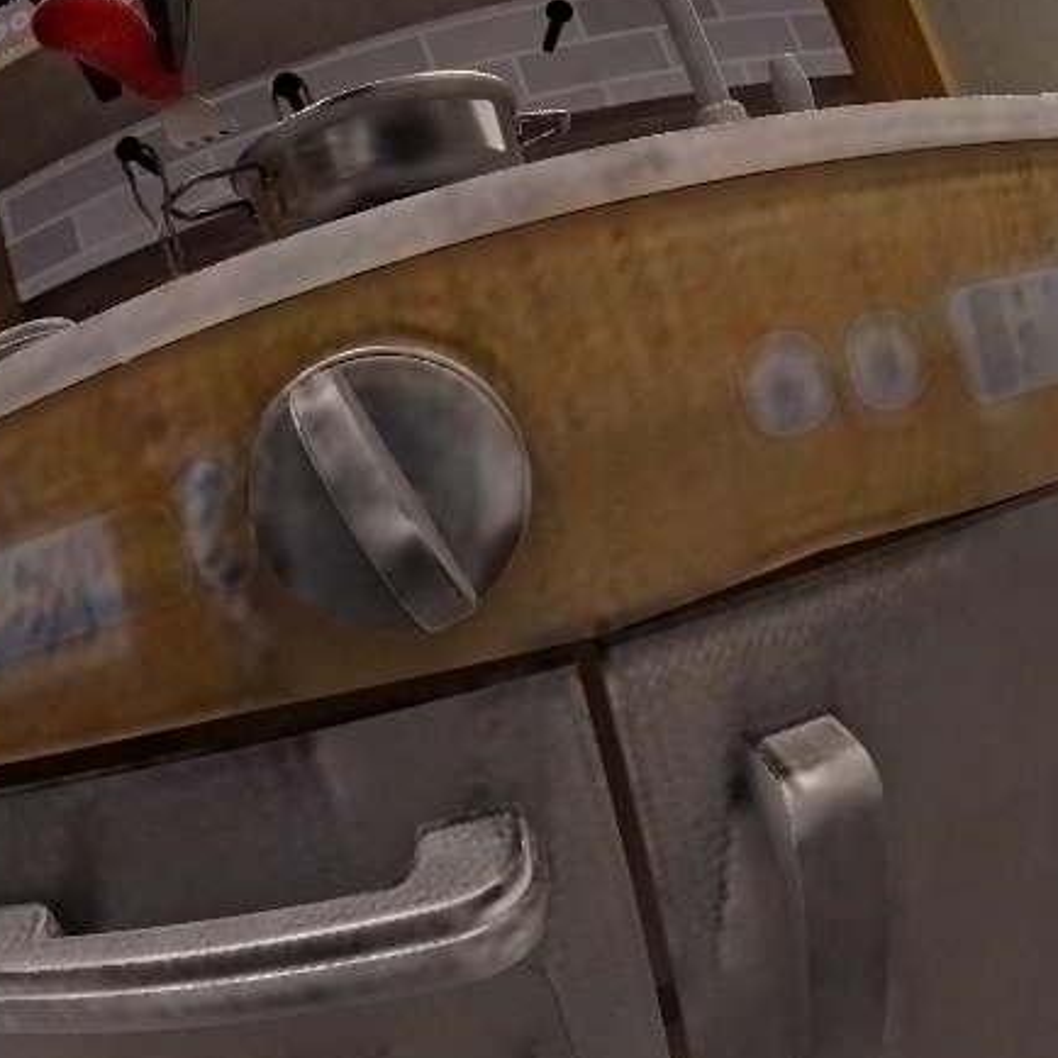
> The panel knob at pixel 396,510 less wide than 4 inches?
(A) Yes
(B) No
A
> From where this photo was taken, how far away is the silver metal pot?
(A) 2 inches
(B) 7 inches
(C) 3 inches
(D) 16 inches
B
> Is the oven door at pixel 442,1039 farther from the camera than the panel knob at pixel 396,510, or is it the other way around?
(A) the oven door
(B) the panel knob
A
